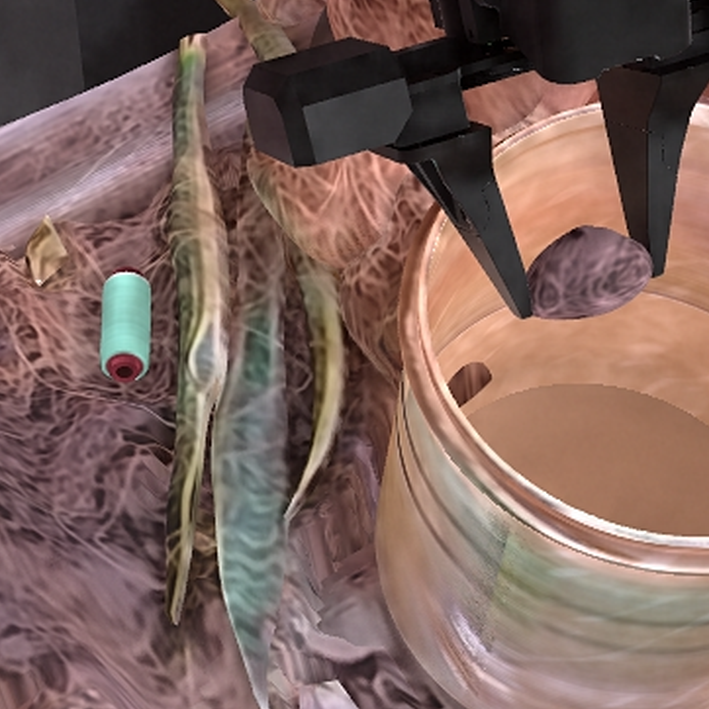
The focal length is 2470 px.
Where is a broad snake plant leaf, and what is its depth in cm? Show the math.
Location: (263, 506)
Opposite edges: (213, 419), (287, 419)
Apparent size = 287 - 213 = 74 px
Real size ≈ 3.0 cm
Distance = focal length × real size / apparent size = 2470 × 3.0 / 74 = 100.1 cm
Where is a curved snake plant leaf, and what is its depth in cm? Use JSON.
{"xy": [324, 337], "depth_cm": 100.2}
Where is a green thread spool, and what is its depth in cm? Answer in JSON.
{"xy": [116, 298], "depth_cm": 101.4}
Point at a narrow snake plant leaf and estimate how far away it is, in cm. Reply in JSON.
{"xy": [192, 155], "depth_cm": 106.6}
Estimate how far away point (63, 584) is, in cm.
93.0
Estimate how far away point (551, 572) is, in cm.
82.7
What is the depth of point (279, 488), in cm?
98.1
